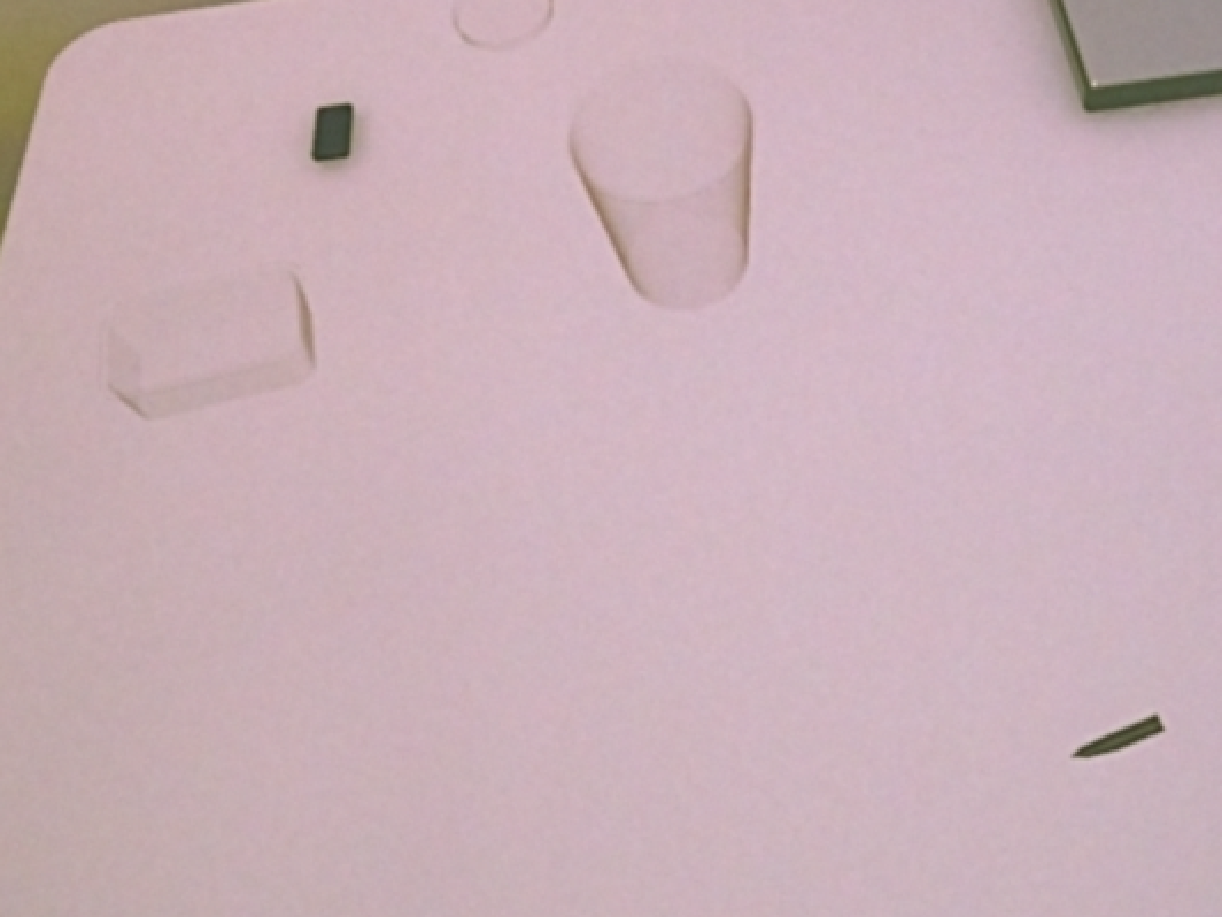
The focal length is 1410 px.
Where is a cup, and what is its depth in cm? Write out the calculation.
Location: (637, 166)
Endpoints: (660, 55), (660, 307)
Size in the image = 307 - 55 = 252 px
Real size: about 11.0 cm
Distance = focal length * real size / size in the image = 1410 * 11.0 / 252 = 61.5 cm
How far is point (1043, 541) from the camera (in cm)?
54.7
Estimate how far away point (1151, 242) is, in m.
0.619
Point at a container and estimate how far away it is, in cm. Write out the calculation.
Location: (141, 350)
Endpoints: (99, 369), (312, 317)
Size in the image = sqrt((312 - 99)^2 + (369 - 317)^2) = 219 px
Real size: about 9.6 cm
Distance = focal length * real size / size in the image = 1410 * 9.6 / 219 = 61.8 cm
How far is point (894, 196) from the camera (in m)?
0.653
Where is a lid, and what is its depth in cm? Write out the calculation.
Location: (504, 21)
Endpoints: (450, 10), (553, 10)
Size in the image = 553 - 450 = 103 px
Real size: about 5.5 cm
Distance = focal length * real size / size in the image = 1410 * 5.5 / 103 = 75.3 cm
